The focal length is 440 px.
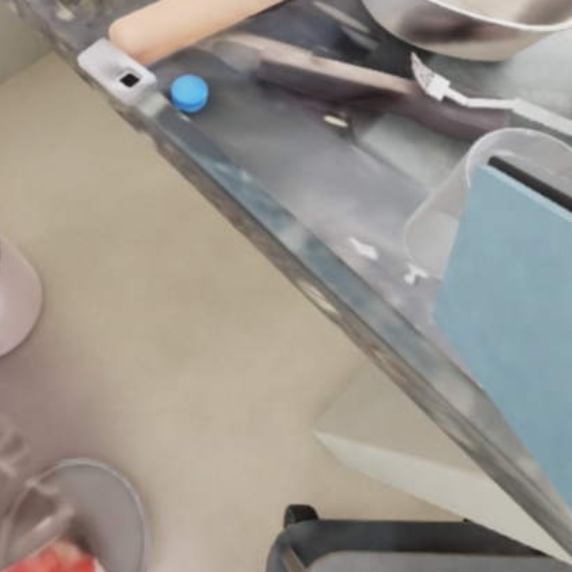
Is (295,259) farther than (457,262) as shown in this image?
Yes

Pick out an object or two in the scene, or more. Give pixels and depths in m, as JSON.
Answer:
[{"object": "dark flat utensil", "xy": [432, 111], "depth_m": 0.349}, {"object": "small white block", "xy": [106, 54], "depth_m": 0.293}, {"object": "fork", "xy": [531, 113], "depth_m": 0.364}]

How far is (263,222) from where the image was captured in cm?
30.1

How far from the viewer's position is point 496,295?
0.07m

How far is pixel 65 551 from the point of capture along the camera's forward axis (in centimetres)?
87.8

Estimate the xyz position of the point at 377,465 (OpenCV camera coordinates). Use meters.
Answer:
(0.125, 0.262, 0.824)

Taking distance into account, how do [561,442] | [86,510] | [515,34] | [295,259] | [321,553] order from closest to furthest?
[561,442]
[295,259]
[515,34]
[321,553]
[86,510]

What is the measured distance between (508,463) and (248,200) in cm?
20.6

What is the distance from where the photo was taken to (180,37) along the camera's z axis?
1.032ft

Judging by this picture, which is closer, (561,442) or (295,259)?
(561,442)

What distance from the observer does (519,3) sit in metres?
0.40

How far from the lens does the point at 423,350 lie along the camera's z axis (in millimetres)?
304

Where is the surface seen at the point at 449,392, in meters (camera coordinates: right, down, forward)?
(0.087, 0.054, 0.302)

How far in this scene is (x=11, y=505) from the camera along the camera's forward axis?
0.89 metres

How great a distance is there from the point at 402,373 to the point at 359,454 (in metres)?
0.60

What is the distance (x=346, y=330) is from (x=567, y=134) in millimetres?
234

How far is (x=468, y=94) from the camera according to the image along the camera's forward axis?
35.5 cm

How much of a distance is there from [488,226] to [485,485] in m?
0.50
